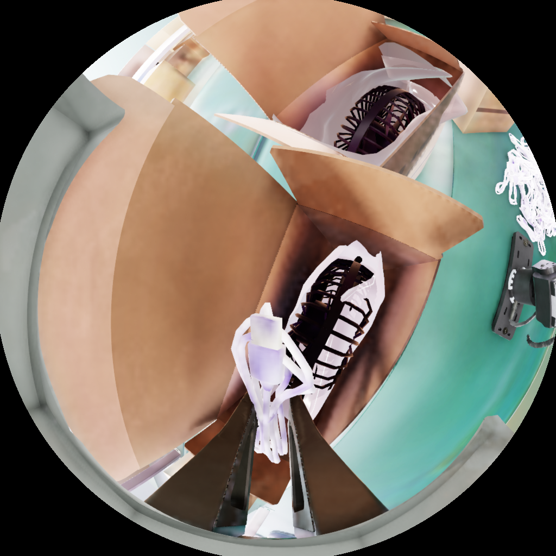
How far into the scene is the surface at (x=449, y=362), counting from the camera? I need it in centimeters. Roughly 23.3 centimeters.
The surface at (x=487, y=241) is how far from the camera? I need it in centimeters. Depth: 20.2 centimeters.
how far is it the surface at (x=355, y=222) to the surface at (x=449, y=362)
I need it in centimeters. Best guess: 35.5 centimeters.
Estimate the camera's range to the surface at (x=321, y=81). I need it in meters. Maybe 0.100 meters.
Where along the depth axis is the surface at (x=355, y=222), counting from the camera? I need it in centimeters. Depth: 9.5 centimeters.
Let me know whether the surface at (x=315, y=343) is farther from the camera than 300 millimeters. No.
